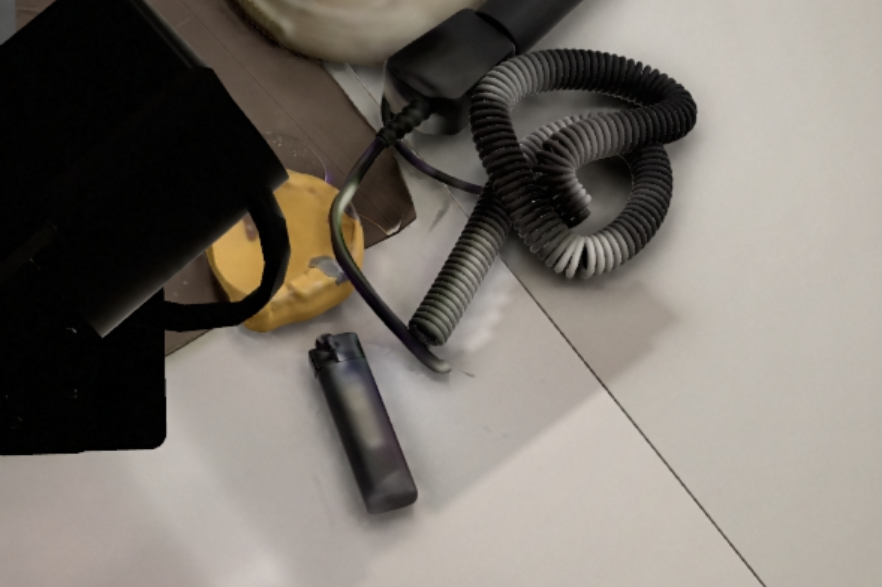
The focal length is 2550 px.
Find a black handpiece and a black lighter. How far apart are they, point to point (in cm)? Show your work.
Black handpiece: pixel (463, 71), depth ~ 99.3 cm
Black lighter: pixel (330, 358), depth ~ 93.5 cm
Offset across the image ~ 12.0 cm
Depth offset = 99.3 - 93.5 = 5.8 cm
Total distance = sqrt(offset across the image**2 + depth offset**2) = sqrt(12.0**2 + 5.8**2) = 13.3 cm
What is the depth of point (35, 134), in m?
0.56
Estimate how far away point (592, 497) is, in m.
0.93
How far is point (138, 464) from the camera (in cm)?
91.6
